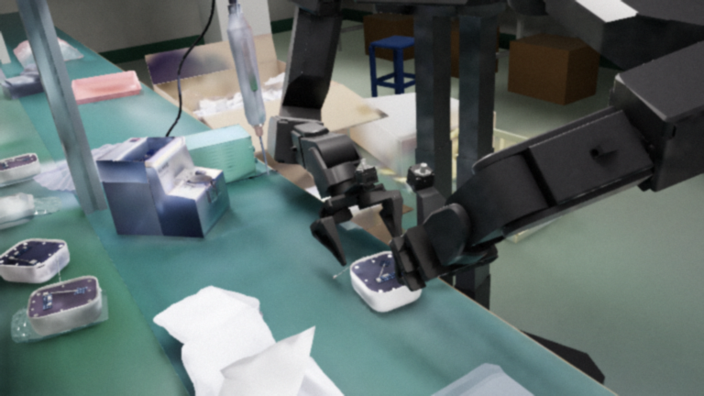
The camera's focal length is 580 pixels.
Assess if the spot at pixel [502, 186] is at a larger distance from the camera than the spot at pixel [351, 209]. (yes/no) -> No.
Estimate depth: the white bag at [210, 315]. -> 81.6 centimetres.
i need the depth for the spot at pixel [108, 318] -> 91.5 centimetres.
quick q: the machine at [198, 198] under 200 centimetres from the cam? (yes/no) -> Yes.
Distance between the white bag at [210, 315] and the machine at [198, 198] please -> 32.3 centimetres.
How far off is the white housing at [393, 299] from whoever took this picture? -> 85.7 centimetres.
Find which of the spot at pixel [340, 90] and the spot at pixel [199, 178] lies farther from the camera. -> The spot at pixel [340, 90].
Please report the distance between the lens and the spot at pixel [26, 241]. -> 108.3 centimetres.
